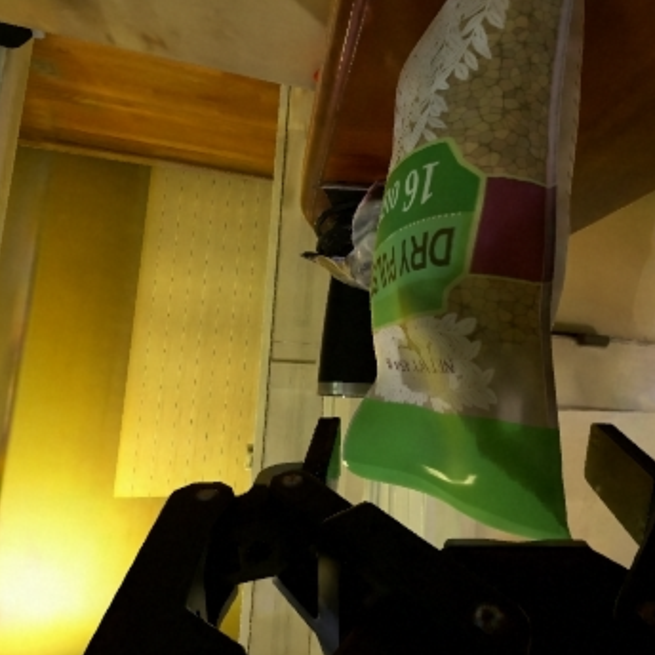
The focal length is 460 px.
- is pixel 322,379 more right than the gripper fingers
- No
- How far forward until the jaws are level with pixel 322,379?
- About 30.7 centimetres
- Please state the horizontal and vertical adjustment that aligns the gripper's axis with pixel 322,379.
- Left by 9.2 centimetres, down by 8.8 centimetres
